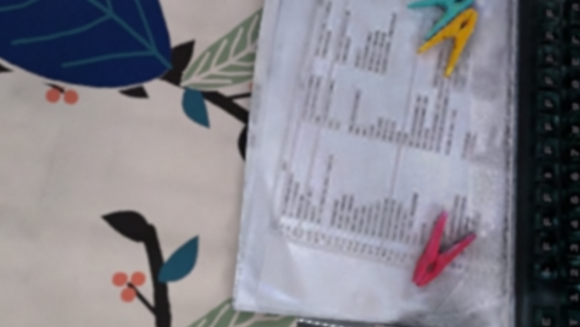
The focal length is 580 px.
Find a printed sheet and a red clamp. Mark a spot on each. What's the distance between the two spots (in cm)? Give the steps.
Printed sheet: at (415, 159), depth ≈ 42.9 cm
Red clamp: at (454, 251), depth ≈ 41.7 cm
Offset in the image plane ≈ 7.1 cm
Depth offset = 42.9 − 41.7 = 1.2 cm
Total distance = √(offset in the image plane² + depth offset²) = √(7.1² + 1.2²) = 7.2 cm
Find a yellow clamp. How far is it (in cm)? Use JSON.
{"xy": [451, 28], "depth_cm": 43.8}
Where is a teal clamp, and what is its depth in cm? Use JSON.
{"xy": [451, 5], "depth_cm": 44.0}
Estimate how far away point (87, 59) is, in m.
0.40
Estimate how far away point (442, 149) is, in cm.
43.4
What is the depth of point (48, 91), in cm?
39.8
